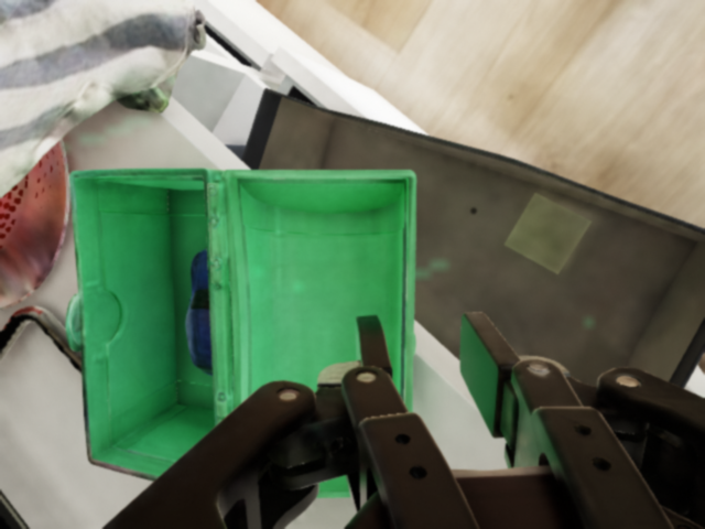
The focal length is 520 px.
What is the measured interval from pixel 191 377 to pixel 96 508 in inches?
5.61

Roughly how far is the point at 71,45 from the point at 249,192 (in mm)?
158

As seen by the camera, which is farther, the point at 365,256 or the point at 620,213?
the point at 620,213

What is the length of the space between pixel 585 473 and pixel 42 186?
0.346 metres

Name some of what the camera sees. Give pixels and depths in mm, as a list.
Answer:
- note [543,235]: 403 mm

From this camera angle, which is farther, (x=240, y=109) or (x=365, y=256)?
(x=240, y=109)

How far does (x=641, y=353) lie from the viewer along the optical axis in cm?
37.2

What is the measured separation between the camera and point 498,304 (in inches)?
16.55

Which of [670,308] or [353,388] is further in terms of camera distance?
[670,308]

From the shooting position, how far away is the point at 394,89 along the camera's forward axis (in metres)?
0.847

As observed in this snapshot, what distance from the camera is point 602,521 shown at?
74 mm

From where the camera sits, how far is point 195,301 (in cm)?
26.1

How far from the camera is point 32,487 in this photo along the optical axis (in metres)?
0.377

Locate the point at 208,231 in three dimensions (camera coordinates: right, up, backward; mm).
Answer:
(-58, 13, -208)

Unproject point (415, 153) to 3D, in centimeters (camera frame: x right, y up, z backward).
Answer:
(5.3, 9.3, -43.5)

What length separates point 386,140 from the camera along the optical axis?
443mm

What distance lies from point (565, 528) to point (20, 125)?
30.8 cm

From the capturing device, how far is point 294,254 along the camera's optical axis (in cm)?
24.3
